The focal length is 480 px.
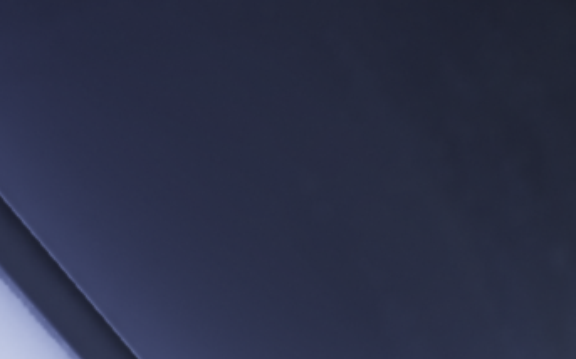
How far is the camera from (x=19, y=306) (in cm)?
7.7

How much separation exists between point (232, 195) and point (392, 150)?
0.60 inches

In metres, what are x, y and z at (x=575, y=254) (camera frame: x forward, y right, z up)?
(0.035, 0.018, -0.005)

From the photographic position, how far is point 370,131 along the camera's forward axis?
0.119ft

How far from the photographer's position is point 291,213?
43 millimetres

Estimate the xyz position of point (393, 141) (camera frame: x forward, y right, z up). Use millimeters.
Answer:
(36, 7, 2)

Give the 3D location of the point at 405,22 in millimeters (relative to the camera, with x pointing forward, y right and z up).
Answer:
(32, 6, 9)

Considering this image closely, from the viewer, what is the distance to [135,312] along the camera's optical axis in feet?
0.208

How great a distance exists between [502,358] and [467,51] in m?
0.025

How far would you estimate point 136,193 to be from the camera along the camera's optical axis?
0.050 metres

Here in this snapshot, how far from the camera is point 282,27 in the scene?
35 mm

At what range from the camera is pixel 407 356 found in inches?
1.81

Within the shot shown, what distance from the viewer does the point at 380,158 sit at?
3.7cm

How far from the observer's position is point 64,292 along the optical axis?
7.2 centimetres
